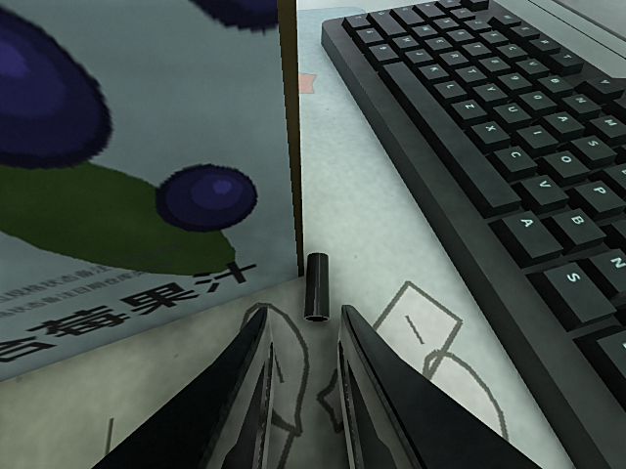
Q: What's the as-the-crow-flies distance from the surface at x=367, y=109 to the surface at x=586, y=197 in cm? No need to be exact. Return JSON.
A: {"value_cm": 11}
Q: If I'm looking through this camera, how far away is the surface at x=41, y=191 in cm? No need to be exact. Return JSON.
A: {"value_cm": 4}
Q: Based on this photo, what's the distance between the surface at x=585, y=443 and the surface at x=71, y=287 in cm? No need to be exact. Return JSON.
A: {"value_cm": 15}
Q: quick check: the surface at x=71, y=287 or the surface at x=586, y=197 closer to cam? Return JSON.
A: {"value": "surface at x=71, y=287"}
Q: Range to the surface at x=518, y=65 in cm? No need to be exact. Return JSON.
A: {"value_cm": 16}
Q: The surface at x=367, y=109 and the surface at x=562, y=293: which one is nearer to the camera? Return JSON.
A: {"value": "surface at x=562, y=293"}
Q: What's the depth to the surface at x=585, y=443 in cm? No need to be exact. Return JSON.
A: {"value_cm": 8}
